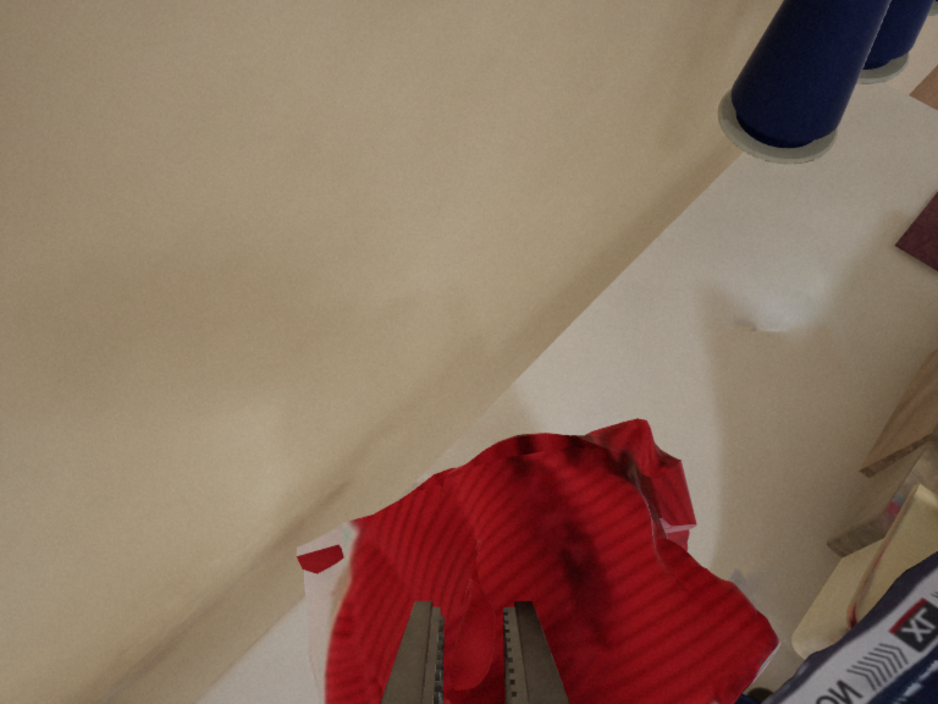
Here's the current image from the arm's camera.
In the wrist camera's image, what's the vertical gap between the navy thread cone at <825, 34> and the gripper's pointing direction? [centimeters] Format: JSON Use signs: + is down.

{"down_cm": -23.2}

How much does the wrist need to advance for the fingertips to be even with the navy thread cone at <825, 34>? [centimeters] Format: JSON

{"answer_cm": 25.8}

From the jaws, how far left or right is the navy thread cone at <825, 34>? [centimeters] Format: JSON Positive means left.

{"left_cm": -20.7}

